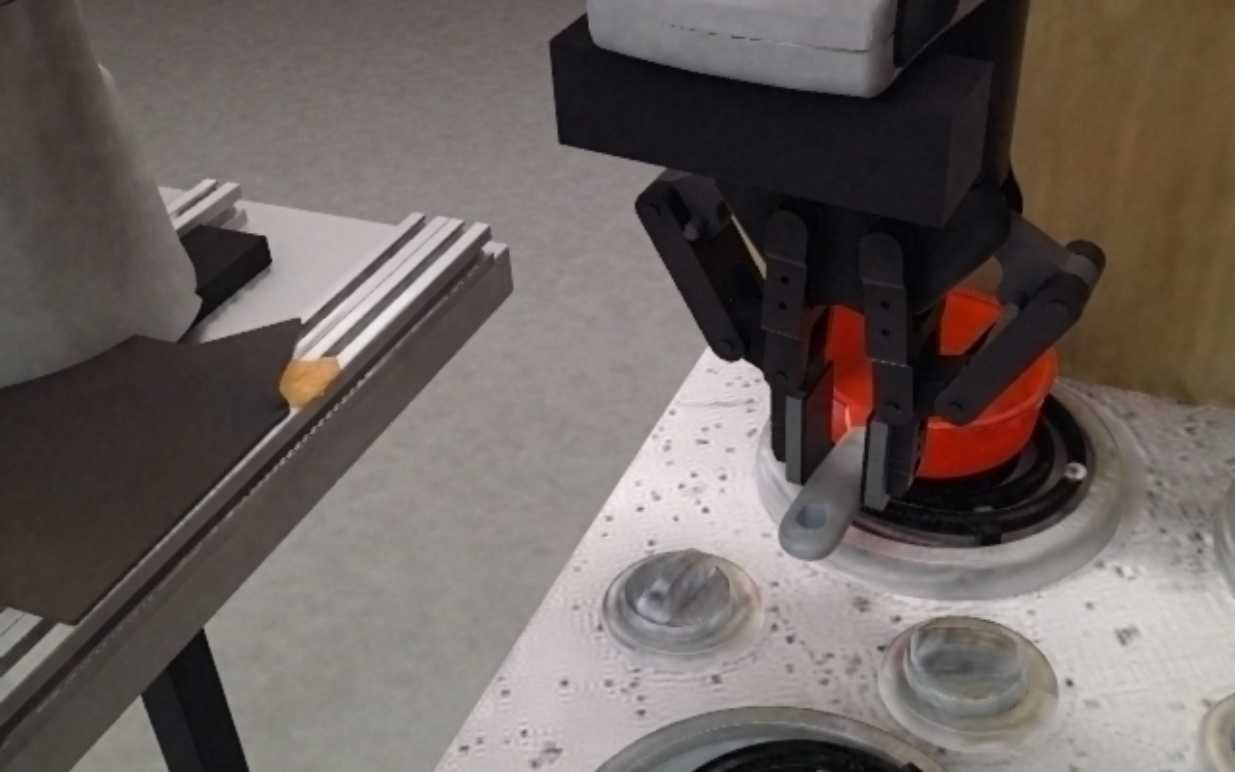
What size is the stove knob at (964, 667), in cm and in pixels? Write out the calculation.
Actual span ~ 3.6 cm
Edge pixels: (903, 667), (1022, 667)
Span in pixels = 1022 - 903 = 119 px
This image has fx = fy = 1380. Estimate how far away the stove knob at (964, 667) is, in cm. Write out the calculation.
Depth = focal length * actual span / span in pixels = 1380 * 3.6 / 119 = 41.7 cm
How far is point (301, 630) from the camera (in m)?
1.330
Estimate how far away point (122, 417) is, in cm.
47.6
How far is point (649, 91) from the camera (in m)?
0.293
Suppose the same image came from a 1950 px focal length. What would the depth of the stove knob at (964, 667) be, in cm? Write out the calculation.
Depth = focal length * actual span / span in pixels = 1950 * 3.6 / 119 = 59.0 cm
